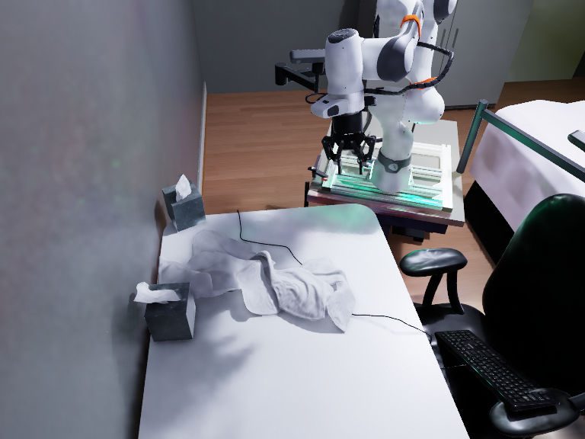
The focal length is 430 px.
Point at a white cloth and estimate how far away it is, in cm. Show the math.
Position in the image: (208, 264)
Opposite edges: (250, 312), (264, 250)
Apparent size = √((264 − 250)² + (312 − 250)²) = 64 px
True size ≈ 20.7 cm
Distance from the camera = focal length × true size ÷ apparent size = 430 × 20.7 ÷ 64 = 139.1 cm
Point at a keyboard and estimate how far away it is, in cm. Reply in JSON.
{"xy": [473, 355], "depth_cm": 138.0}
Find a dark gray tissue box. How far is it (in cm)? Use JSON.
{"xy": [159, 319], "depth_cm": 114.4}
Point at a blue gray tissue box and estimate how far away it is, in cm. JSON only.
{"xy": [188, 215], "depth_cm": 152.3}
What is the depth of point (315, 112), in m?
1.029
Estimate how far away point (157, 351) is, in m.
1.193
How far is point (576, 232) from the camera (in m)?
1.242
